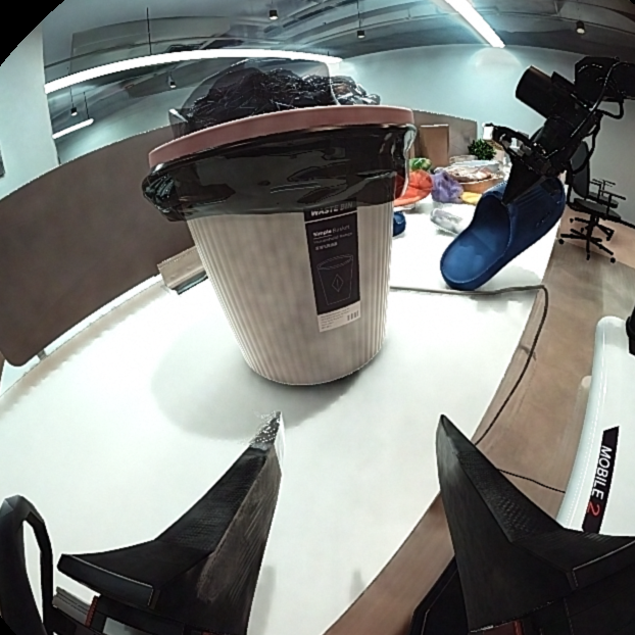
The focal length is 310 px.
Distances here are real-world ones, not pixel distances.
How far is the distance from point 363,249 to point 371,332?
99 millimetres

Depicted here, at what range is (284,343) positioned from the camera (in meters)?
0.286

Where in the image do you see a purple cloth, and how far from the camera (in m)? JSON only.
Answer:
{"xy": [448, 193], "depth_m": 0.855}

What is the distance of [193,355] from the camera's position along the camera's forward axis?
40.5 centimetres

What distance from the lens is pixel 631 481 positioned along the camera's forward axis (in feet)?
0.475

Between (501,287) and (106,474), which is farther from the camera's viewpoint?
(501,287)

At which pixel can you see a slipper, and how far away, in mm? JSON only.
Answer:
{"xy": [527, 226], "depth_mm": 356}

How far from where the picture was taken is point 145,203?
566 millimetres

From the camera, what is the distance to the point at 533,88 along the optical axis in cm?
25.0

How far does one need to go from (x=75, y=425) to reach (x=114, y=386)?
0.087m

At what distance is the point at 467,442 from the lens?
0.266 ft

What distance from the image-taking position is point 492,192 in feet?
1.235

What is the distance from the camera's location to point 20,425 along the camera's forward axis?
32.5cm

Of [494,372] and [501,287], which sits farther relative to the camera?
[501,287]

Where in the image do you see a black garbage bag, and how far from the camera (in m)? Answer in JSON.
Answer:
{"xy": [340, 181], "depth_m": 0.185}

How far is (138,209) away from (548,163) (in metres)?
0.731

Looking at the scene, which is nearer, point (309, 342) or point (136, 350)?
point (309, 342)

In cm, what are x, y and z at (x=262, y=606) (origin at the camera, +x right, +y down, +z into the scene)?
(-4.7, 20.8, 14.9)

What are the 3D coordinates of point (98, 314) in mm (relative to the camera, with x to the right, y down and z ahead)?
(-505, -16, 580)

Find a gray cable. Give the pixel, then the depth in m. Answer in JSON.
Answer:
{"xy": [531, 287], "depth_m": 0.413}

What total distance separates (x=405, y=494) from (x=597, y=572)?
0.216 m
